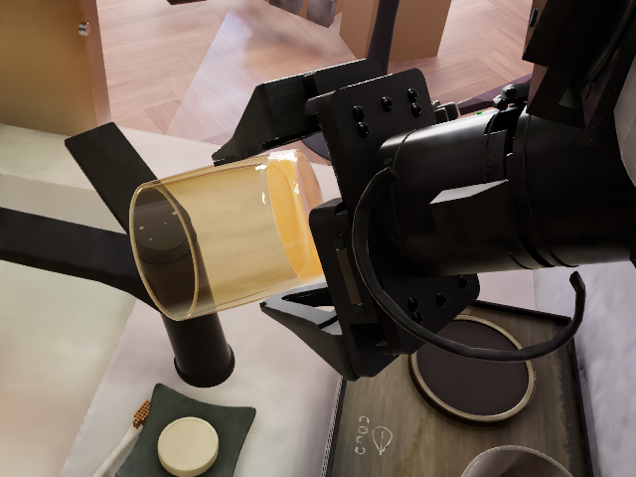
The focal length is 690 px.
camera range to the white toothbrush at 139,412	53.8 cm
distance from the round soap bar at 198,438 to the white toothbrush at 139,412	5.3 cm
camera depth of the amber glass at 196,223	30.9 cm
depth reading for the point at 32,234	50.5 cm
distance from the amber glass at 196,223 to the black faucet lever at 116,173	20.9 cm
